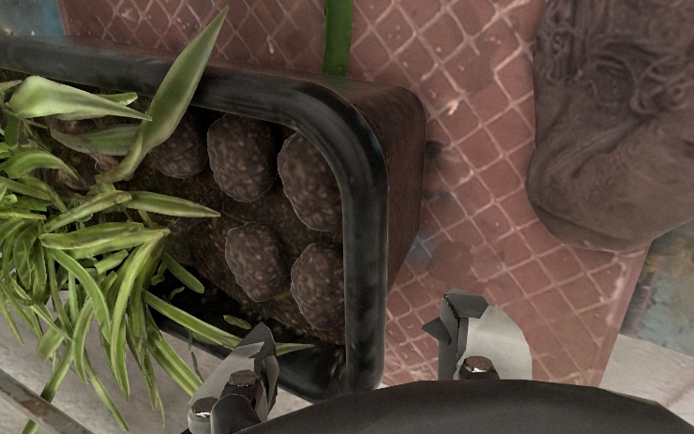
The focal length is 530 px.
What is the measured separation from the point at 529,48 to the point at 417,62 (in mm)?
69

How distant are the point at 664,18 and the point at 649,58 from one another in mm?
17

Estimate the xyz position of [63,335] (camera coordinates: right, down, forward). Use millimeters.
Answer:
(-200, 84, 379)

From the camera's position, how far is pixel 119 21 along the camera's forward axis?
46.0 centimetres

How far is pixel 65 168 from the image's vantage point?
32.8cm

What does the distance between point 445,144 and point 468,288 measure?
110mm

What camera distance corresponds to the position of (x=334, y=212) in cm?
26.7

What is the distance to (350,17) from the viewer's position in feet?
1.132

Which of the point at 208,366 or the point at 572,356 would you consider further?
the point at 208,366

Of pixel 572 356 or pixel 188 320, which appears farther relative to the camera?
pixel 572 356

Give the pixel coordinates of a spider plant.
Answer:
(66, 105)

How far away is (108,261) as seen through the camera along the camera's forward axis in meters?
0.334

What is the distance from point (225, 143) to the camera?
0.284m

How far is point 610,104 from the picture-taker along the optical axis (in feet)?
0.876

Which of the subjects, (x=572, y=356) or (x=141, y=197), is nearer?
(x=141, y=197)

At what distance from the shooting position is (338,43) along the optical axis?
0.356 m

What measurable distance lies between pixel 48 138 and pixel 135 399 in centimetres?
23.8

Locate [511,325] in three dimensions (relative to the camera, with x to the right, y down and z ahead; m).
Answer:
(0.046, 0.030, 0.146)
